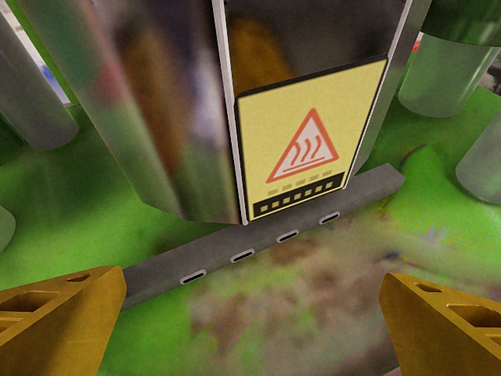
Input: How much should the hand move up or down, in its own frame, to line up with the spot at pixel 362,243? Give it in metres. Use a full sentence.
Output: In the end effector's frame, the vertical correction needed to align with the spot at pixel 362,243 is 0.019 metres down.
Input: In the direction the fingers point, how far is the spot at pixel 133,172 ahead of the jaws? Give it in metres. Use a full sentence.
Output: Ignoring sideways offset, the spot at pixel 133,172 is ahead of the fingertips along the tool axis by 0.016 metres.
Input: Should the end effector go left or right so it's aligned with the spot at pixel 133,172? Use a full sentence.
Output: From the hand's current position, the spot at pixel 133,172 is to the left.
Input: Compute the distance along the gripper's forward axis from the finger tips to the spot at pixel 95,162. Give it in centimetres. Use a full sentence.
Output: The fingertips would draw level with the spot at pixel 95,162 after a forward move of 10.8 centimetres.
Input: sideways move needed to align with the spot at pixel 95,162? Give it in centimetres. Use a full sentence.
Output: To line the gripper up with the spot at pixel 95,162, it needs to move 11.6 centimetres to the left.
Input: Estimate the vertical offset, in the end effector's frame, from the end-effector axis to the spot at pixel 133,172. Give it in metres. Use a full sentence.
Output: For the arm to point straight at the spot at pixel 133,172, its up/down shift in the tool frame is 0.035 metres up.
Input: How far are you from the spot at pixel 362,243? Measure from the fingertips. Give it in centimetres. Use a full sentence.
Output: The spot at pixel 362,243 lies roughly 7.7 centimetres from the fingertips.
